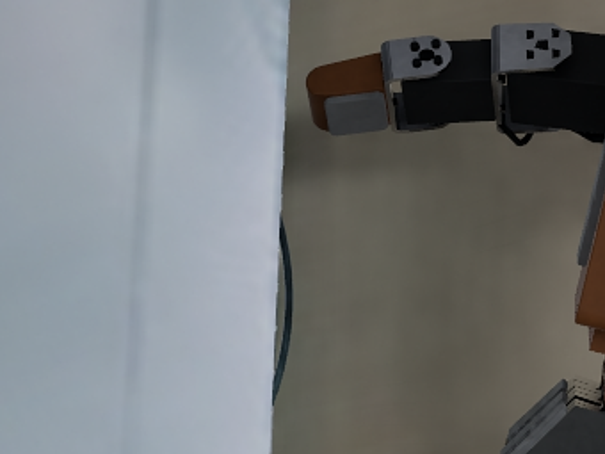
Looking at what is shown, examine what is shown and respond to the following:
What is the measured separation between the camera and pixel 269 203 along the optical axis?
3.619 feet

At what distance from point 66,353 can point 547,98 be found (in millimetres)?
262

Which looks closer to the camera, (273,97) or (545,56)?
(273,97)

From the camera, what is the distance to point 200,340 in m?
1.094

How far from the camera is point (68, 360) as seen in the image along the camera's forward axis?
1.093 meters

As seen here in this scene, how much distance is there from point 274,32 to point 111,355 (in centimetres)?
12.7

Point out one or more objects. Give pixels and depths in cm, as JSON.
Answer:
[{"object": "glass turntable plate", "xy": [282, 365], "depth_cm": 129.4}]

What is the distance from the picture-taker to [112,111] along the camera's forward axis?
1111 mm

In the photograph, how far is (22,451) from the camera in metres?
1.087

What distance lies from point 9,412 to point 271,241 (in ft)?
0.354

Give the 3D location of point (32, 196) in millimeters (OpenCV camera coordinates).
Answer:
(-94, -11, 1105)

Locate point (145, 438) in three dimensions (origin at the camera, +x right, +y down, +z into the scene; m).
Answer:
(-0.054, 0.073, 1.087)

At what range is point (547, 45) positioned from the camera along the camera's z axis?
125.6 centimetres

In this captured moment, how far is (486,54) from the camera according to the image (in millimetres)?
1263

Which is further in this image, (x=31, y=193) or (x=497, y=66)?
(x=497, y=66)

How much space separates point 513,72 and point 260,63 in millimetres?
168

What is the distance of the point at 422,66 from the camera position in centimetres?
125.8
